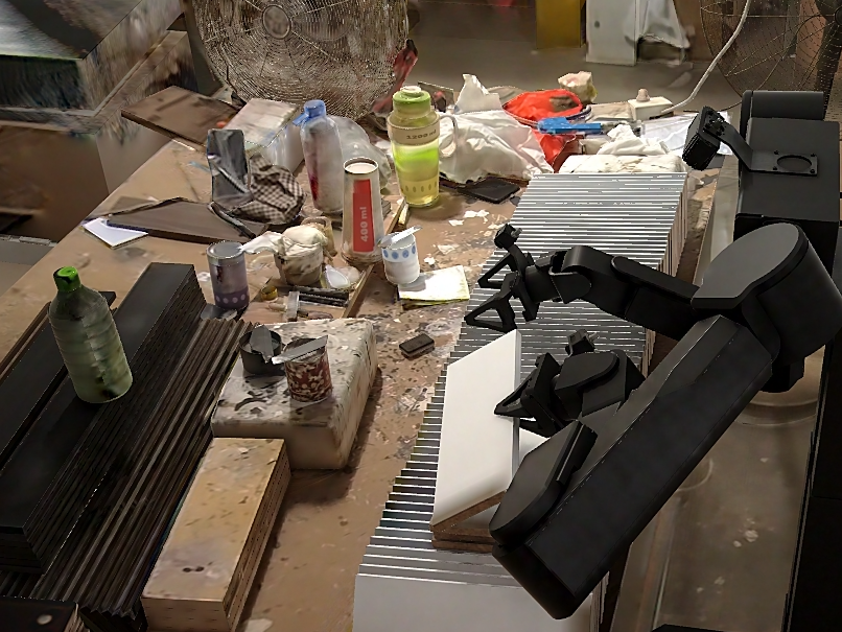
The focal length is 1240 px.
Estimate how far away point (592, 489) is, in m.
1.153
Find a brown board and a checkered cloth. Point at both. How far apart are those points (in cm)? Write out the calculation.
Brown board: at (183, 213), depth ≈ 248.2 cm
Checkered cloth: at (272, 207), depth ≈ 247.5 cm
Gap in the image plane ≈ 18.0 cm
Depth gap = 248.2 - 247.5 = 0.7 cm
Total distance = sqrt(gap in the image plane^2 + depth gap^2) = sqrt(18.0^2 + 0.7^2) = 18.0 cm
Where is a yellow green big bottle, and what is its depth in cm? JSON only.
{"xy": [413, 163], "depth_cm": 250.8}
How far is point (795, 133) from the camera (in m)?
1.510
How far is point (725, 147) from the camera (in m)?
2.670
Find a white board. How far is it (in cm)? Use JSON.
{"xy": [467, 464], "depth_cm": 150.2}
